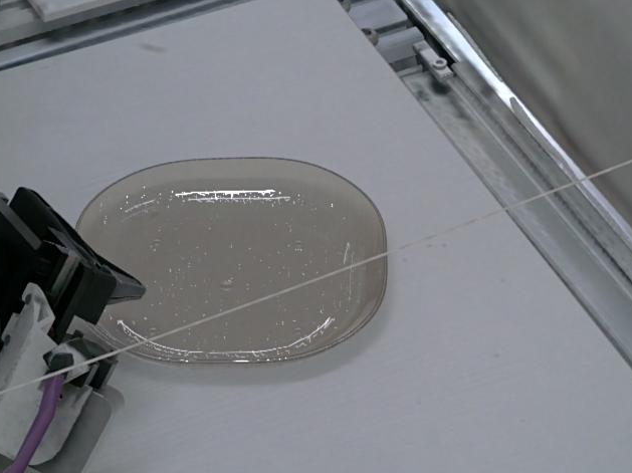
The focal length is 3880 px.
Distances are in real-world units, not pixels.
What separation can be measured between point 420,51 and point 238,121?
12.4cm

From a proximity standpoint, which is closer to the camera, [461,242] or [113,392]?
[113,392]

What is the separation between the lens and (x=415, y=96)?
198.6cm

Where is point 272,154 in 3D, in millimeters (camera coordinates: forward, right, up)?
(1894, -21, 40)

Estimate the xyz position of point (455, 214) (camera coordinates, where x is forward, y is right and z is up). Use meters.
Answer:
(1.861, 0.067, 0.011)

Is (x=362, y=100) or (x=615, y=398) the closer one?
(x=615, y=398)

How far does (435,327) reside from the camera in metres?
1.799

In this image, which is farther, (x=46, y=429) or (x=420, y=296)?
(x=420, y=296)

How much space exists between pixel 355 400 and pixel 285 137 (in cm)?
19.1

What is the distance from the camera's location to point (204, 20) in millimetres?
1974

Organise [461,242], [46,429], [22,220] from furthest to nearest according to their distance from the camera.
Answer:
[461,242] → [22,220] → [46,429]

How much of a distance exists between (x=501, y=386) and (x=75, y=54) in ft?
1.042

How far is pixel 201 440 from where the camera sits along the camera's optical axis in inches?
68.49

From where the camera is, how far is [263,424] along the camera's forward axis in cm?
174.8

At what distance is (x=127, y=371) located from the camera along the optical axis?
1.774m

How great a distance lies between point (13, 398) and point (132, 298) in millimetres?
157

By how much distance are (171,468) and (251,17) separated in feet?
1.090

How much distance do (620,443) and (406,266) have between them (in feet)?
0.499

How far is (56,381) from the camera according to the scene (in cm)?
158.1

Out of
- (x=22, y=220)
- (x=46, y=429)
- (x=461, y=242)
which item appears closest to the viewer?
(x=46, y=429)

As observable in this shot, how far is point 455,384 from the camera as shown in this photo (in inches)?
69.70

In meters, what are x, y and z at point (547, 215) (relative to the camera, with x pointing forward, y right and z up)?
(1.913, 0.114, 0.010)

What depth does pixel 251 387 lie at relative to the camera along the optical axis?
69.56 inches
